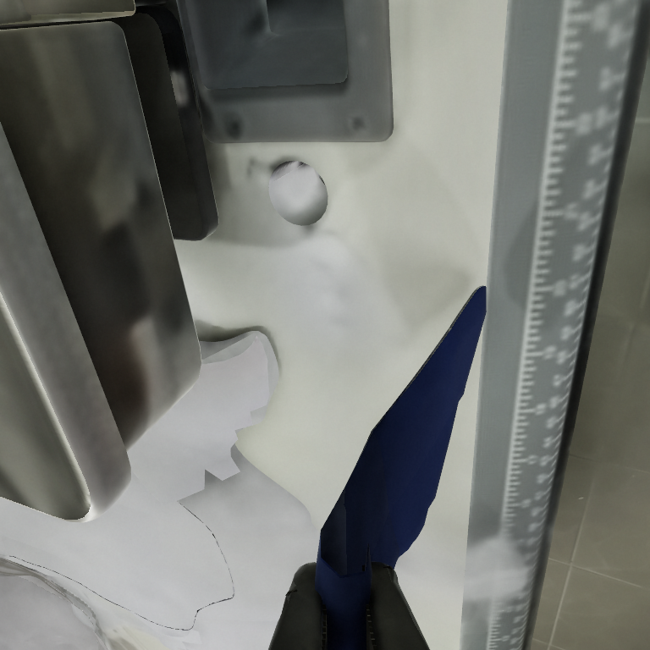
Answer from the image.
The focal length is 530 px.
Judging by depth only, is the point at (372, 539) nearer to the viewer than the point at (244, 76)? Return a boolean. true
The flat pointed blue sheet at pixel (388, 481) is how far from the camera? Tell me briefly. Looks like 123 mm.
What is the depth value of the point at (76, 290)? Answer in a sentence. That's 117 mm.
I'm trying to figure out if the point at (592, 52) or the point at (288, 637) is closer to the camera. Which? Tell me briefly. Looks like the point at (288, 637).
Distance of the point at (244, 76) relative to the flat pointed blue sheet at pixel (388, 481)? Answer in a sentence. They're about 137 mm apart.
Tell me the distance between the point at (465, 578) and the point at (288, 637). Tell me briefly. roughly 206 mm
